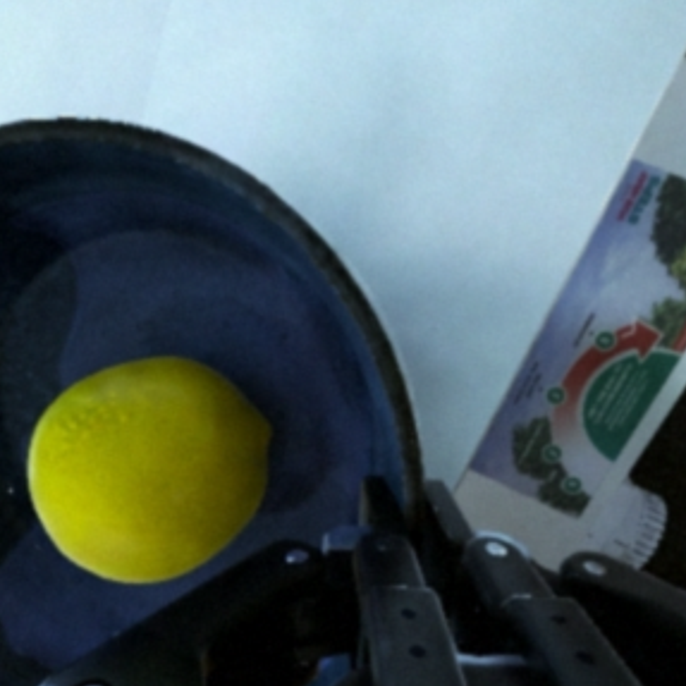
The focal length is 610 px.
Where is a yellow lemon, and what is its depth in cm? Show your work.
Location: (108, 479)
Opposite edges: (61, 551), (230, 382)
Size in pixels = sqrt((230 - 61)^2 + (551 - 382)^2) = 239 px
Real size ≈ 6.7 cm
Depth = focal length * real size / size in pixels = 610 * 6.7 / 239 = 17.1 cm
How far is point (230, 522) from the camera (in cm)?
17.2
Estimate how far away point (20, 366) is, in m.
0.22
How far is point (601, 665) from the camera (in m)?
0.09
